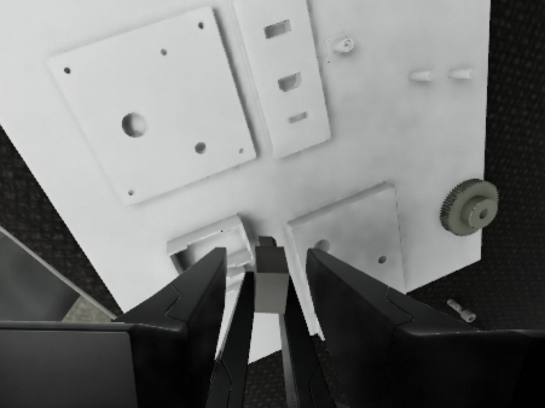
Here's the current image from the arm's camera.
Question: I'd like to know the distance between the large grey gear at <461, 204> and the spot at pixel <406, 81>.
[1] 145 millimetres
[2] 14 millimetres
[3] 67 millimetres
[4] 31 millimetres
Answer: [1] 145 millimetres

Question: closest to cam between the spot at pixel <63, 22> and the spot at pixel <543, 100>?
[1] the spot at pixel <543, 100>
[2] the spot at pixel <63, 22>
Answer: [2] the spot at pixel <63, 22>

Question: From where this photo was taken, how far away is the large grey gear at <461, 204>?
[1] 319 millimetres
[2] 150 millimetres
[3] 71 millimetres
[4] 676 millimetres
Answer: [1] 319 millimetres

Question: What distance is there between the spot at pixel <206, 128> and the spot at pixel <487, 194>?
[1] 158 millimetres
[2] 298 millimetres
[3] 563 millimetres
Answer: [2] 298 millimetres

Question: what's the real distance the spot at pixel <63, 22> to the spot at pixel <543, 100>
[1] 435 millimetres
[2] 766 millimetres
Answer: [1] 435 millimetres

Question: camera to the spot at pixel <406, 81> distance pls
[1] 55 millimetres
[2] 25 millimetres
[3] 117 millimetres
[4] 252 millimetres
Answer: [4] 252 millimetres

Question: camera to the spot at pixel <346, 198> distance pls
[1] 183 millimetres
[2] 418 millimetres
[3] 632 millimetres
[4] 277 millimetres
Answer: [4] 277 millimetres

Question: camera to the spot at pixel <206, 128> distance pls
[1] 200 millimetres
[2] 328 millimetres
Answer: [1] 200 millimetres

